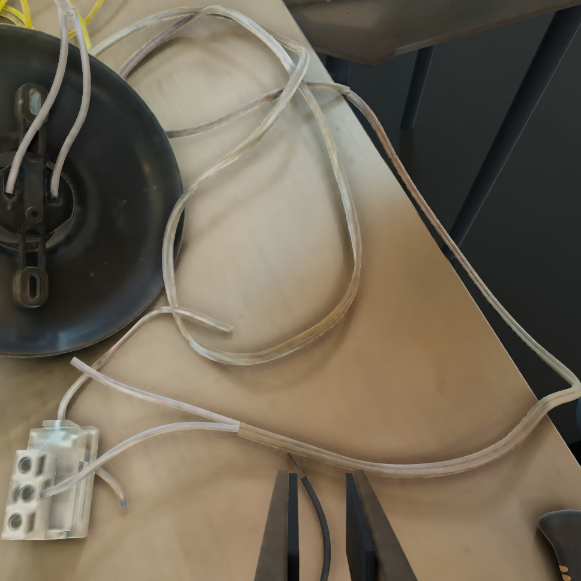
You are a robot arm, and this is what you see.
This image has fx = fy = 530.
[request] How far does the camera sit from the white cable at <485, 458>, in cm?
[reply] 21.7 cm.
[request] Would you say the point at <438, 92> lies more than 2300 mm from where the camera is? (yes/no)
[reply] No.
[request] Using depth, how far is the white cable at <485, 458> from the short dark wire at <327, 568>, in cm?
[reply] 7.8 cm.
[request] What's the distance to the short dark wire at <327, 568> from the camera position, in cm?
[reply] 21.3 cm.
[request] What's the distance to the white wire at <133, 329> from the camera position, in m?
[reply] 0.261 m.
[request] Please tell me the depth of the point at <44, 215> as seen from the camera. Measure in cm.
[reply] 24.1 cm.
